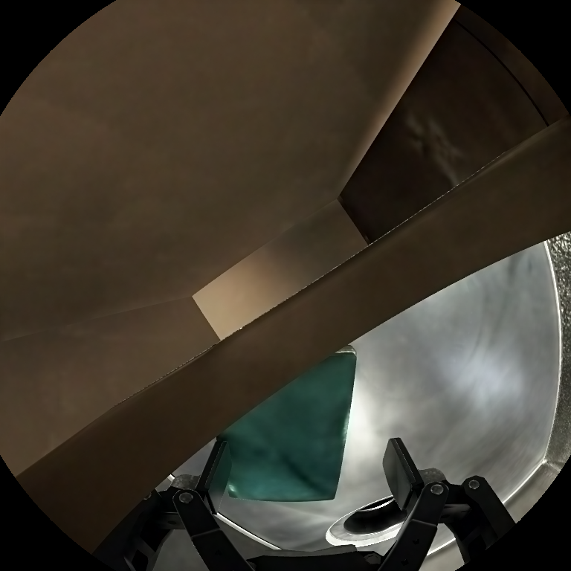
State whether the point at (427, 203) appears left or right of the gripper. -> Right.
State whether the point at (406, 100) appears left or right of the gripper. -> Right.
State whether the point at (435, 100) appears left or right of the gripper. -> Right.
How far is it, along the gripper's heading, from the fingertips to the point at (427, 203), in centimetres? A rough figure will do. Say it as you would aloud. -> Twenty-three centimetres.
how far ahead along the gripper direction is the point at (435, 100)
[centimetres] A rough figure will do. Say it as you would aloud. -> Eight centimetres.
